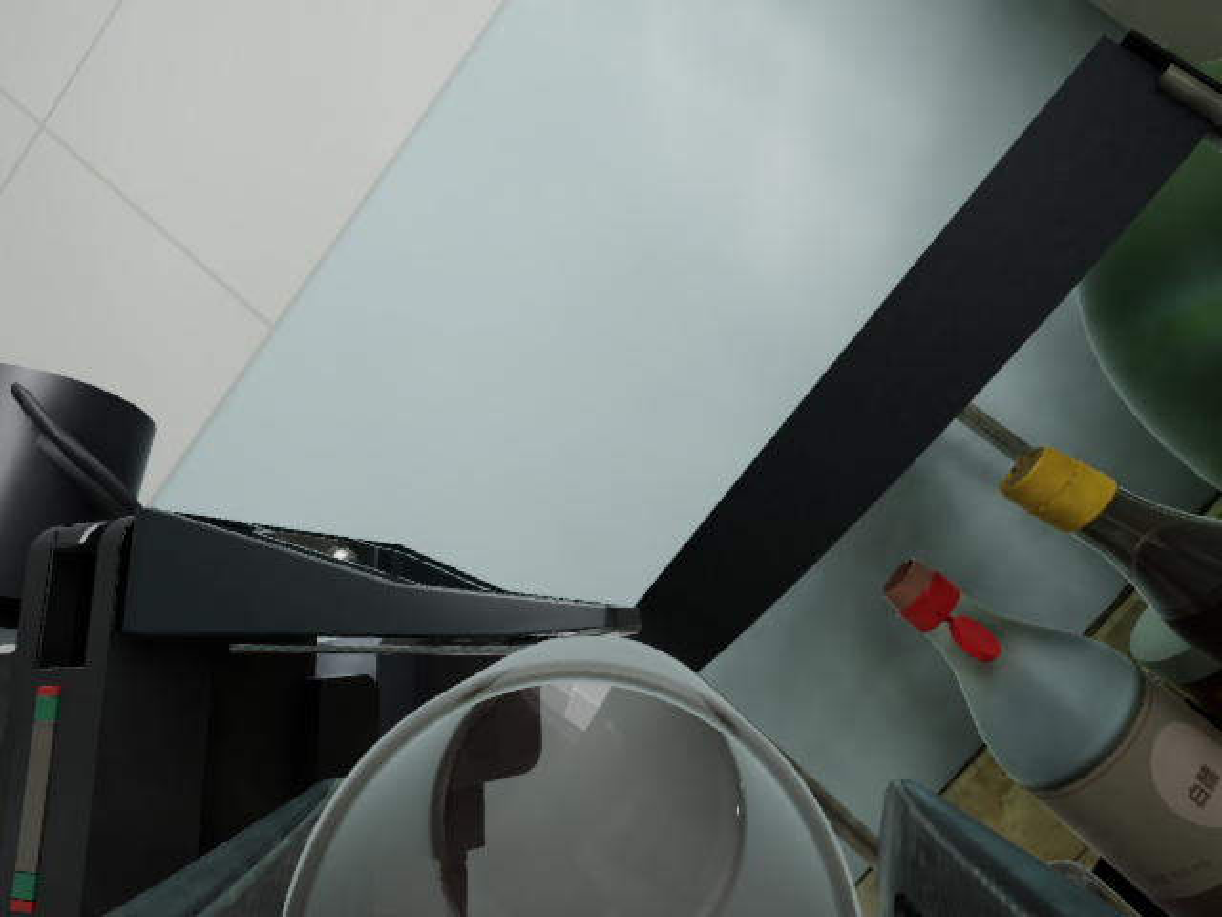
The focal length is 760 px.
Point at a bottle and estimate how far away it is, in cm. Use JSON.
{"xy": [1102, 705], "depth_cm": 35.0}
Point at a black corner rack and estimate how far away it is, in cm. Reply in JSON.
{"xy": [879, 377], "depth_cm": 27.7}
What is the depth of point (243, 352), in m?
0.636
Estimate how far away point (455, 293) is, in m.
0.598
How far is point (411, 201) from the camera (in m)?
0.606
